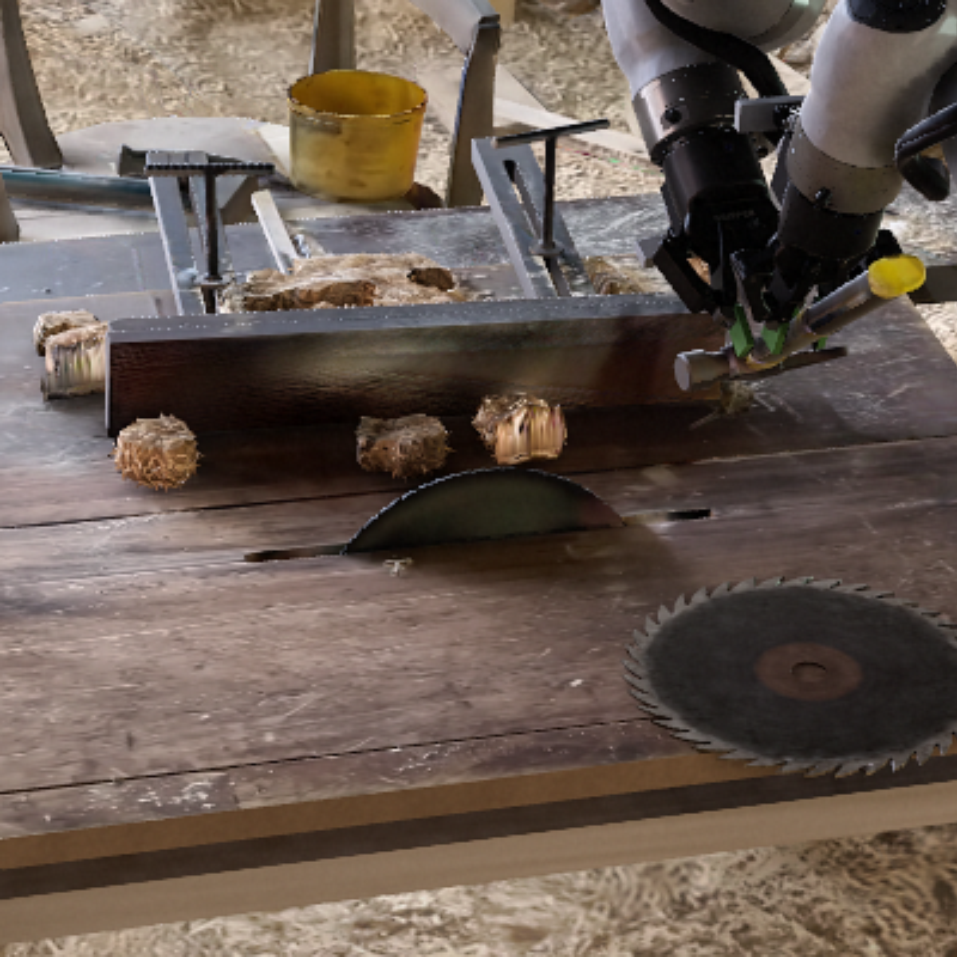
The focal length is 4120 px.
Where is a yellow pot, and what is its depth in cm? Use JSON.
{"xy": [336, 142], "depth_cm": 438.0}
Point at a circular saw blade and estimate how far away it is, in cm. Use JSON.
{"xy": [864, 714], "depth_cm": 301.2}
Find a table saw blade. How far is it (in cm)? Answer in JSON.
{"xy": [441, 506], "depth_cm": 318.3}
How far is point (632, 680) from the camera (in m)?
3.031
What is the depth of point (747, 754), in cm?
295.4
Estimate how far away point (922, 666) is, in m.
3.075
